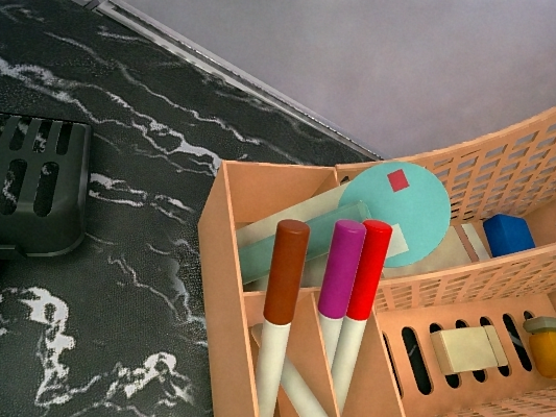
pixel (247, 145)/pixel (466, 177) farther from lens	Pixel (247, 145).
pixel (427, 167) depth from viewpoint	256 millimeters.
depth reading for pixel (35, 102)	281 millimeters.
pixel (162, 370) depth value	225 millimeters.
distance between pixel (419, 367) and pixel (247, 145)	224 millimeters.
